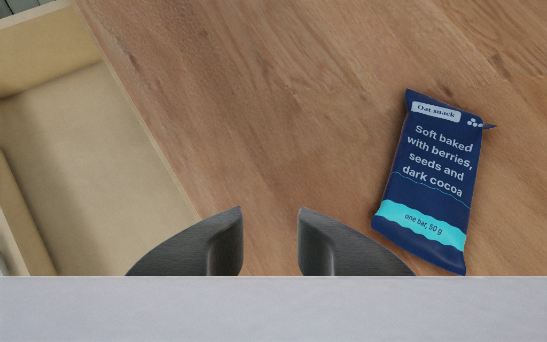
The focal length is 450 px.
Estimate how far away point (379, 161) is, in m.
0.303
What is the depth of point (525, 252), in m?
0.288
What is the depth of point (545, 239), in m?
0.293
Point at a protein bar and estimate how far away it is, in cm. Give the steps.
Pixel: (424, 165)
Edges: (391, 170), (473, 192)
Size in the image = sqrt((473 - 391)**2 + (192 - 170)**2) = 85 px
Actual size ~ 5.5 cm
Distance from the camera = focal length * actual size / size in the image = 450 * 5.5 / 85 = 29.1 cm
